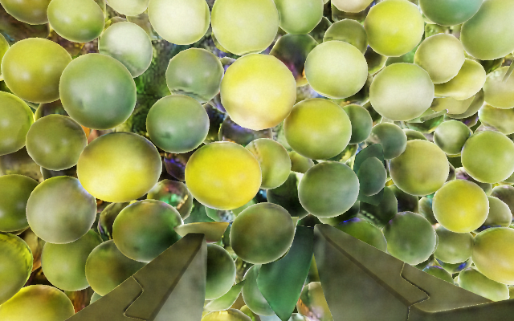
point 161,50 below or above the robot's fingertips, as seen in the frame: above
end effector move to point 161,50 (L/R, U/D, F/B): left by 3.9 cm; up by 5.9 cm; forward by 6.4 cm
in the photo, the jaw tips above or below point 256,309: above
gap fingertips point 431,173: 7.9 cm
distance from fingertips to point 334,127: 4.3 cm
